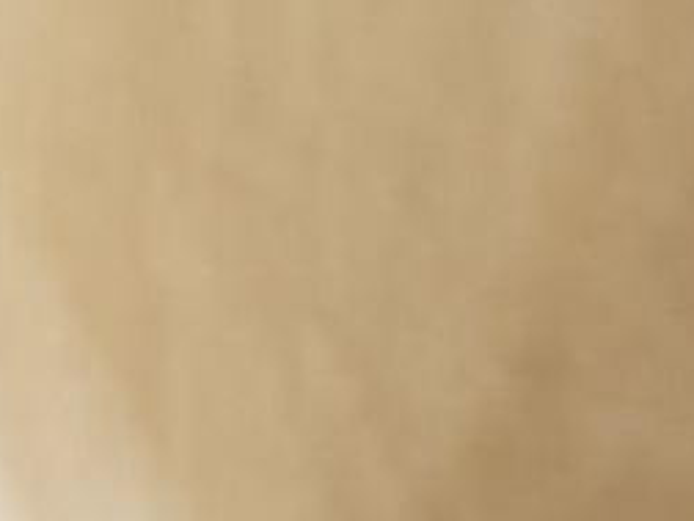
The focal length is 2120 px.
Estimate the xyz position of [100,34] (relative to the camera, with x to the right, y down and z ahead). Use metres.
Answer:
(-0.016, -0.015, 0.142)

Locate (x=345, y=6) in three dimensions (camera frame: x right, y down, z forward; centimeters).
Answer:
(0.0, -1.4, 11.4)

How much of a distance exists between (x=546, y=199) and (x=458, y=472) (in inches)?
0.82

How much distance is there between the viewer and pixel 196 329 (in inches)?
5.58

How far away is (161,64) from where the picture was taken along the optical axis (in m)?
0.136

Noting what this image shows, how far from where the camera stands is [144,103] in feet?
0.457

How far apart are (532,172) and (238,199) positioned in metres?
0.033

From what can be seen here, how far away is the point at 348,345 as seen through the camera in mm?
124

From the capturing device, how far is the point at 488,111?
0.343 ft

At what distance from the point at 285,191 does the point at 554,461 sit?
0.027m

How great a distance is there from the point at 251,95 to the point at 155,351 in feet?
0.095

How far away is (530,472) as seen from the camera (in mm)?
110

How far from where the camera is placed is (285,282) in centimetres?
12.9

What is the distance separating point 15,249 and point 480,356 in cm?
6.5

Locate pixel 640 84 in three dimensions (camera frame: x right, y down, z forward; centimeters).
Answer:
(1.3, -0.8, 9.4)

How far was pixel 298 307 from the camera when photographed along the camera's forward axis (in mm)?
128

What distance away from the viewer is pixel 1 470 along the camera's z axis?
7.26 inches
